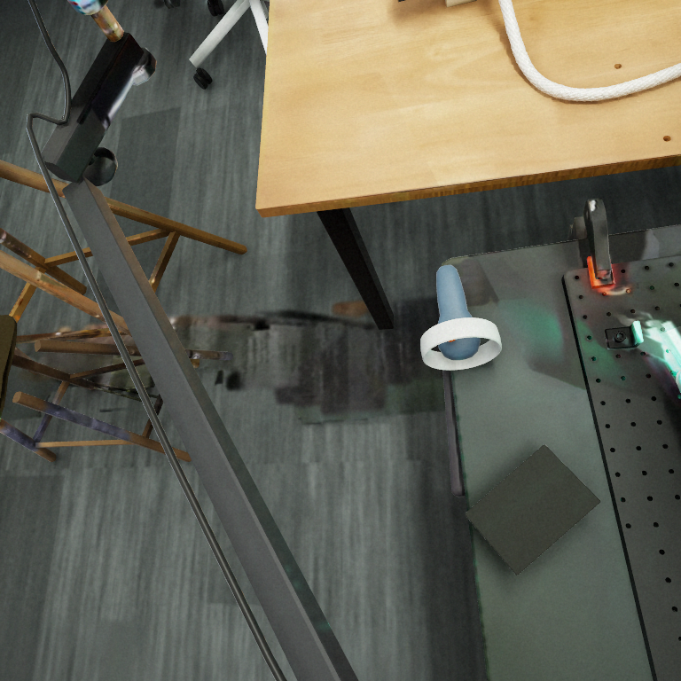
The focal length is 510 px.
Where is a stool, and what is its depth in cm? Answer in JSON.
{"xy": [8, 331], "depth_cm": 113.8}
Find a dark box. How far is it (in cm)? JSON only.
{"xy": [557, 508], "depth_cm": 50.2}
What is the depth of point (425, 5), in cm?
81.0
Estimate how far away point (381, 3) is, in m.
0.834
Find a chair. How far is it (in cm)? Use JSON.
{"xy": [260, 10], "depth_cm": 170.6}
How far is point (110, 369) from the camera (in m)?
1.429
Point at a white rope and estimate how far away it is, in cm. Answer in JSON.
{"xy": [570, 94], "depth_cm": 68.4}
